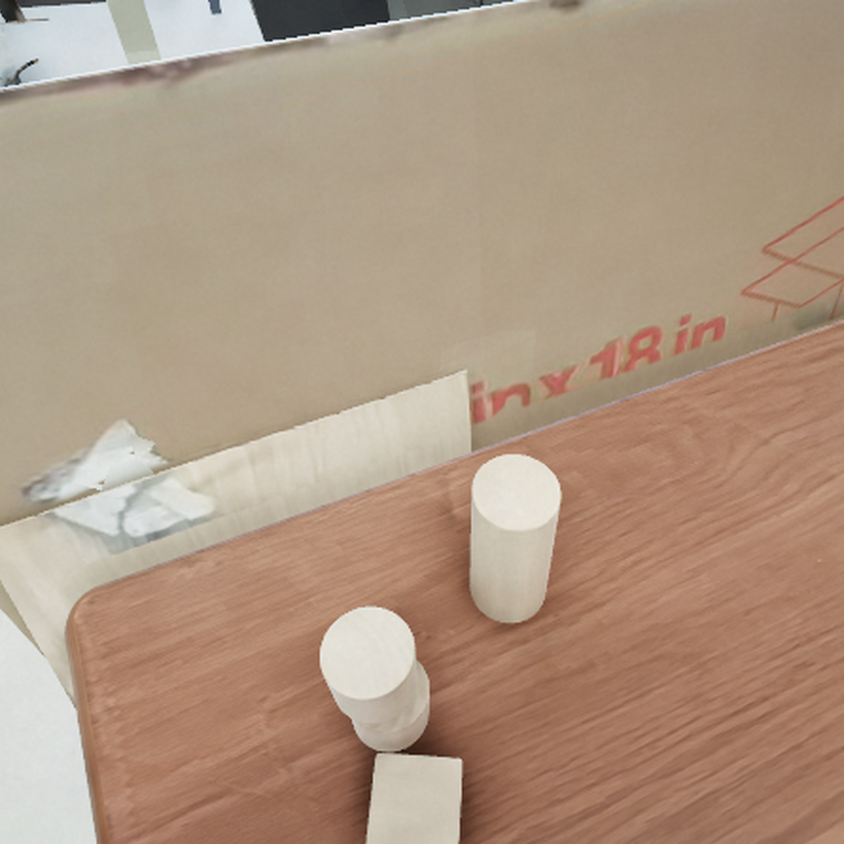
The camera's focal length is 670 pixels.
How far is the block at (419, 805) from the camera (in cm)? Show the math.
True size ≈ 2.9 cm
Endpoints: (371, 802), (459, 808)
Size in pixels = √((459 − 371)² + (808 − 802)²) = 88 px
Depth = focal length × true size ÷ size in pixels = 670 × 2.9 ÷ 88 = 22.1 cm
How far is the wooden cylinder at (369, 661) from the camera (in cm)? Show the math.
True size ≈ 3.7 cm
Endpoints: (369, 607), (369, 722)
Size in pixels = 722 − 607 = 115 px
Depth = focal length × true size ÷ size in pixels = 670 × 3.7 ÷ 115 = 21.6 cm
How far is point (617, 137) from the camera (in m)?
0.27
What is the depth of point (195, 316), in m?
0.24
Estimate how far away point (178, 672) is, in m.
0.26
